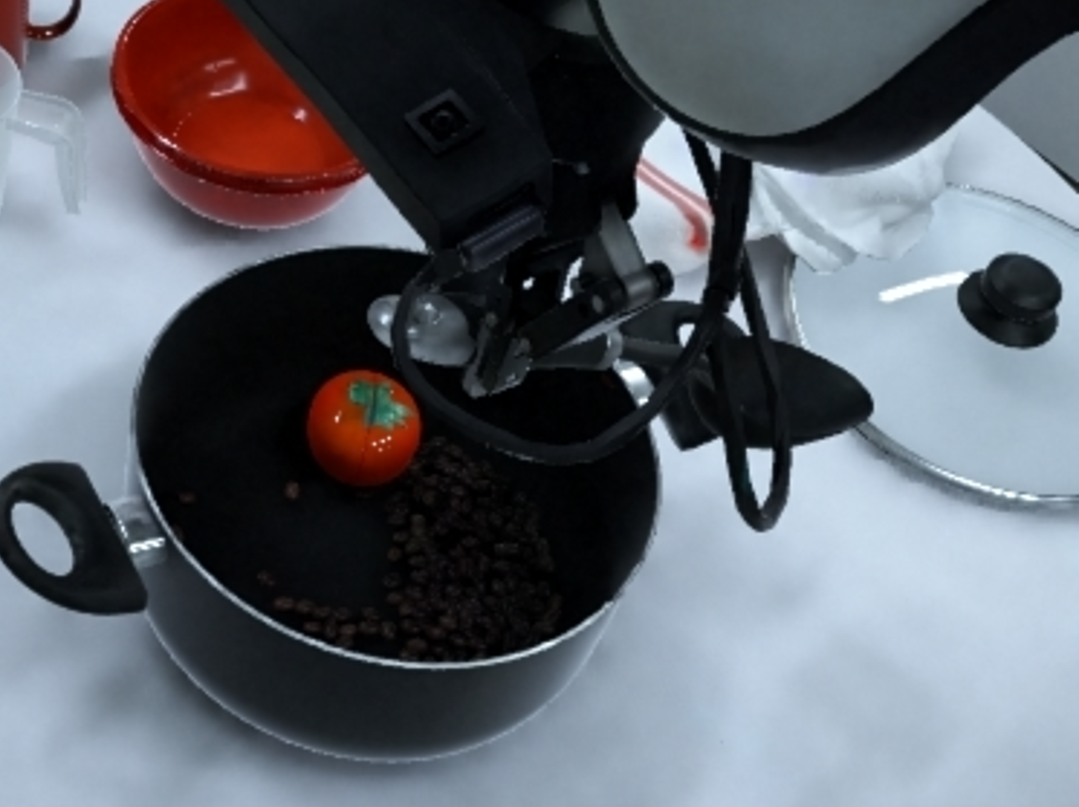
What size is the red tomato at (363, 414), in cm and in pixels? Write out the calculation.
Real size: about 5.9 cm
Edge pixels: (363, 370), (363, 485)
Apparent size = 485 - 370 = 115 px
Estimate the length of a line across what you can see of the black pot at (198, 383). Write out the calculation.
Real size: about 24.7 cm
Edge pixels: (145, 357), (569, 683)
Apparent size = sqrt((569 - 145)^2 + (683 - 357)^2) = 535 px
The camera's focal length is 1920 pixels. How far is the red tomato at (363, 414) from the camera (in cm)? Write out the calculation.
Distance = focal length * real size / apparent size = 1920 * 5.9 / 115 = 98.5 cm
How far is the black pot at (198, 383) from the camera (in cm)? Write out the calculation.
Distance = focal length * real size / apparent size = 1920 * 24.7 / 535 = 88.6 cm
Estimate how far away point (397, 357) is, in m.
0.475
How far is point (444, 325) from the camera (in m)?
0.647
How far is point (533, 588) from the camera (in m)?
0.951
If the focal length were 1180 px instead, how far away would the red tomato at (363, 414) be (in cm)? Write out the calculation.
Distance = focal length * real size / apparent size = 1180 * 5.9 / 115 = 60.5 cm
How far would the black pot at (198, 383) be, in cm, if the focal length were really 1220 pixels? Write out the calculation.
Distance = focal length * real size / apparent size = 1220 * 24.7 / 535 = 56.3 cm
